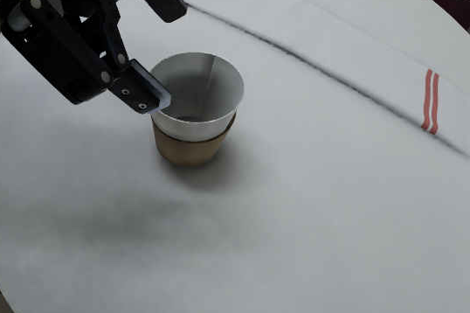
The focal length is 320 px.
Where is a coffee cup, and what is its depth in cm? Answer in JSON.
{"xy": [198, 104], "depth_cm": 31.2}
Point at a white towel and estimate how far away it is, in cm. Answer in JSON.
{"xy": [404, 92], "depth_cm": 42.2}
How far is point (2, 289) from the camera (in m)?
0.19
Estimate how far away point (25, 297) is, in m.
0.19
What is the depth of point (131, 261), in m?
0.24
